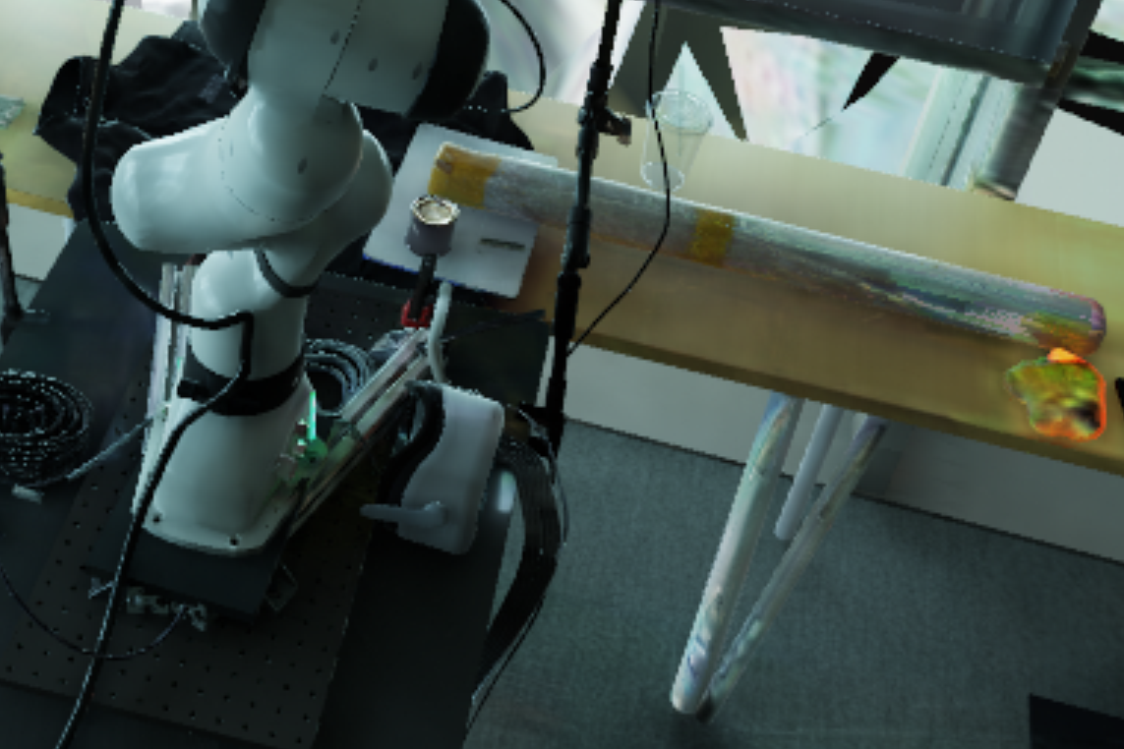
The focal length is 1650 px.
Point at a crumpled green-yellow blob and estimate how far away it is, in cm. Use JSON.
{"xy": [1075, 387], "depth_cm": 197.2}
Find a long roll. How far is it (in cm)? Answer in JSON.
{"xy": [712, 234], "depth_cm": 207.4}
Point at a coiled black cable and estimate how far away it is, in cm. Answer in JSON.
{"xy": [72, 455], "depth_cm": 172.8}
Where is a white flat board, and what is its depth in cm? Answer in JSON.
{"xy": [470, 269], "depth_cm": 205.2}
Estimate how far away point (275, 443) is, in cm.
160.8
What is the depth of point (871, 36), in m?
2.230
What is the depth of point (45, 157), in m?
2.187
